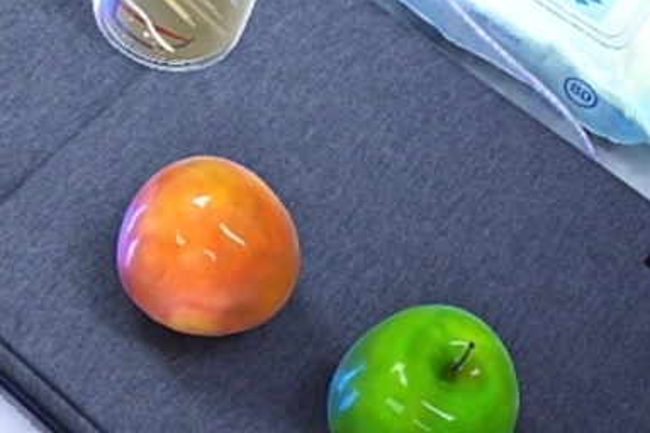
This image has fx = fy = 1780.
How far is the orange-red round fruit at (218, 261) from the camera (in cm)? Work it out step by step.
True span ≈ 7.5 cm
Edge pixels: (143, 186), (272, 315)
Span in the image = sqrt((272 - 143)^2 + (315 - 186)^2) = 182 px
Distance = focal length * true span / span in the image = 1780 * 7.5 / 182 = 73.4 cm
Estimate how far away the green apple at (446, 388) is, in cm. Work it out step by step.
True span ≈ 7.5 cm
Edge pixels: (329, 388), (517, 388)
Span in the image = 517 - 329 = 188 px
Distance = focal length * true span / span in the image = 1780 * 7.5 / 188 = 71.0 cm
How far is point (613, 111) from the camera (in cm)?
87.3
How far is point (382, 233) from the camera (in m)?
0.816
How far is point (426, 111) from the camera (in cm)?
85.9
